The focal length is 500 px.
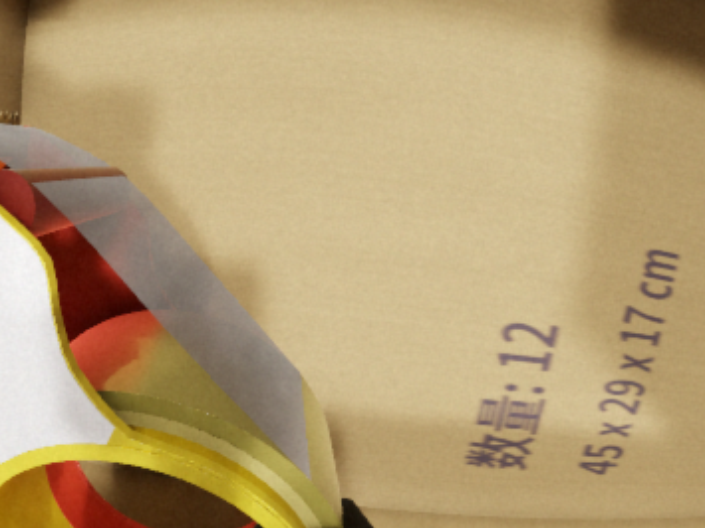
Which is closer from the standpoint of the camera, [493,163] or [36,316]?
[36,316]

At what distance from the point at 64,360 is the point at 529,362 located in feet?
0.627

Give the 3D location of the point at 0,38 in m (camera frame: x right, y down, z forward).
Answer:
(-0.149, -0.107, 0.170)

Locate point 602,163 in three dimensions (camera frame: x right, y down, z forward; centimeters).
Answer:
(10.4, -4.5, 19.2)

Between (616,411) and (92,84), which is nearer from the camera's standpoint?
(92,84)

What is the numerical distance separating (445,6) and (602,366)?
0.168 meters

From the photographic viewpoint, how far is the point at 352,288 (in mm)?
206

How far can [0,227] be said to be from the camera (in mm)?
59

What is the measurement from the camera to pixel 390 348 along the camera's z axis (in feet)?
0.691

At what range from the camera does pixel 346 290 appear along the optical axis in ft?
0.678

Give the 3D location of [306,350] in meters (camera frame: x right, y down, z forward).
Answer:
(-0.020, 0.037, 0.212)

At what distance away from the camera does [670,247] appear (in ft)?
0.645

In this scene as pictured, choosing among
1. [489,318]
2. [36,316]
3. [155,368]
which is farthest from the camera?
[489,318]

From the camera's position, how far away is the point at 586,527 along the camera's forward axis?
0.219 metres

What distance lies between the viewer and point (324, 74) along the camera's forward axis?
0.190 m

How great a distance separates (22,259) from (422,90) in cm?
16.3

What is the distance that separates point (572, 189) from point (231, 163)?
13.9 centimetres

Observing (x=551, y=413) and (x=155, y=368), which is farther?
(x=551, y=413)

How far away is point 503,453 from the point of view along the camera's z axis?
0.219m

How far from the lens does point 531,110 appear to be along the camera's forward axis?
0.620 feet

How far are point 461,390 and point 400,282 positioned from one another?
0.056 m

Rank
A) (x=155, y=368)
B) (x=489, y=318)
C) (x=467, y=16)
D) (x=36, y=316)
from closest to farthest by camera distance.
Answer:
(x=36, y=316) → (x=155, y=368) → (x=467, y=16) → (x=489, y=318)

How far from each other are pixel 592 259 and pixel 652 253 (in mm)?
31
